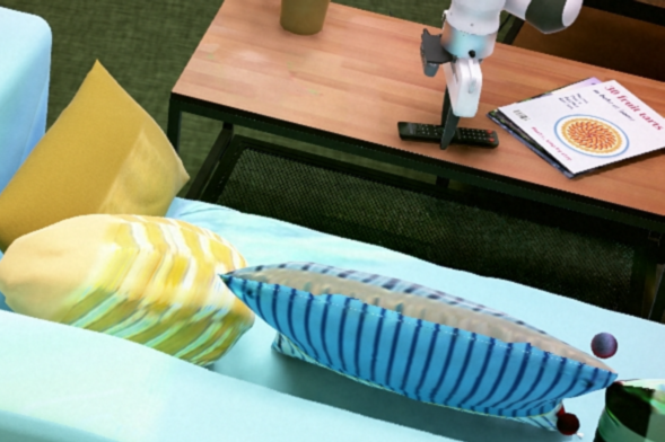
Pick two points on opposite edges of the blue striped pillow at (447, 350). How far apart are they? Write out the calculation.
Real size ≈ 44.2 cm
Endpoints: (223, 282), (585, 393)
Apparent size = √((585 - 223)² + (393 - 282)²) = 379 px
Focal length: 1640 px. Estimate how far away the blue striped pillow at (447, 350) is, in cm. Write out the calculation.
Distance = focal length × real size / apparent size = 1640 × 44.2 / 379 = 191.3 cm
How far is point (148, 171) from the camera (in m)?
2.492
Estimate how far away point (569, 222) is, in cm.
327.1
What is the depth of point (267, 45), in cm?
302.2
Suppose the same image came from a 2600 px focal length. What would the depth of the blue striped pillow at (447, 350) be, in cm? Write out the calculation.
Distance = focal length × real size / apparent size = 2600 × 44.2 / 379 = 303.2 cm
